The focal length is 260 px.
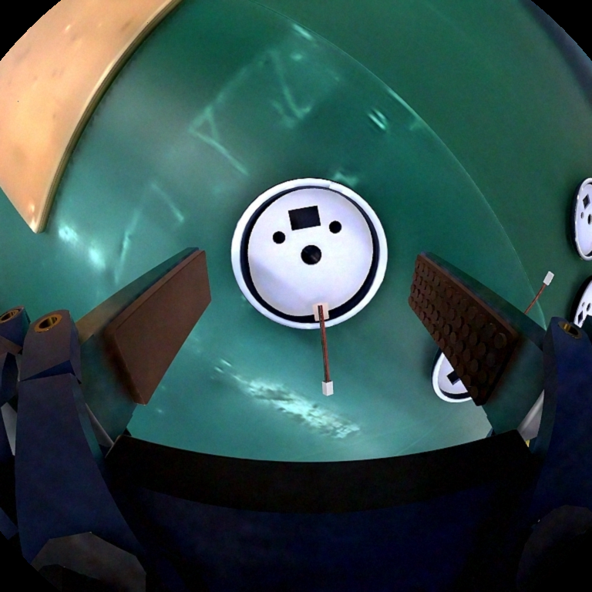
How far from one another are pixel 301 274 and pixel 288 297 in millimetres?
12

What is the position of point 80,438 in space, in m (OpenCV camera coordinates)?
(-0.018, 0.012, 0.014)

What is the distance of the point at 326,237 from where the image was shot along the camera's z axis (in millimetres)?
106

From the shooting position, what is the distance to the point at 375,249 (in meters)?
0.109

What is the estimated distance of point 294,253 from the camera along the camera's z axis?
108 mm

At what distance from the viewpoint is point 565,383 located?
0.72 inches

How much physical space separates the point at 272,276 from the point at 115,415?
0.273 ft

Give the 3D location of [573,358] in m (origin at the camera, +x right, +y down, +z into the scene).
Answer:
(0.041, 0.009, 0.022)

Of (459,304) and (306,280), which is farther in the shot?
(306,280)

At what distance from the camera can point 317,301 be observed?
11.5 centimetres

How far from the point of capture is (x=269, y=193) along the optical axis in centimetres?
9.7

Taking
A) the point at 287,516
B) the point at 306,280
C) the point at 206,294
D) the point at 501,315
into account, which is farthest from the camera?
the point at 306,280

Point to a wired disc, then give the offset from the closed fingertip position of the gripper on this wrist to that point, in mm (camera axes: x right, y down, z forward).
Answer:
[277, 287], offset (-13, 8, 12)

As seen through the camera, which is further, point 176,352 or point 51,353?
point 176,352

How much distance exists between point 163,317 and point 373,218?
0.277 feet

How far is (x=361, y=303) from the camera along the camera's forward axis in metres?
0.113

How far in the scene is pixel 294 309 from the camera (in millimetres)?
117
